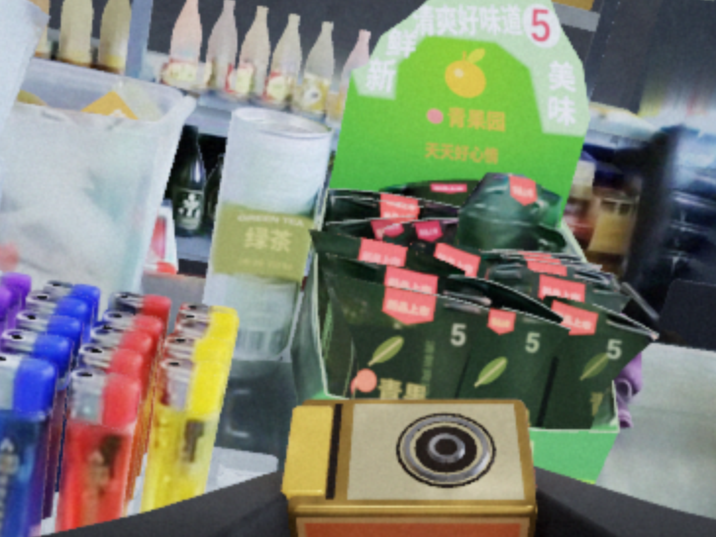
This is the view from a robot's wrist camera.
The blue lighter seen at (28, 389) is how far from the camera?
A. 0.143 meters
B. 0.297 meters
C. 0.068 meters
B
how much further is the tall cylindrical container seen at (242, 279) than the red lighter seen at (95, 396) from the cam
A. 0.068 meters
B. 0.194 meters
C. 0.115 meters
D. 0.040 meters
B
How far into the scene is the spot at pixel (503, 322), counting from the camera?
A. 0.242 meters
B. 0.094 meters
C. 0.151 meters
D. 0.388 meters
D
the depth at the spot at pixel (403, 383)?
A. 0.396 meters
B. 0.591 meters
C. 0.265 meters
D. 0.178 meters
A
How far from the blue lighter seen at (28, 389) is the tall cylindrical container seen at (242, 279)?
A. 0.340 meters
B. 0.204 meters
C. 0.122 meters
B
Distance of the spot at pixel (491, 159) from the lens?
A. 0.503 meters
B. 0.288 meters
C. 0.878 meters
A
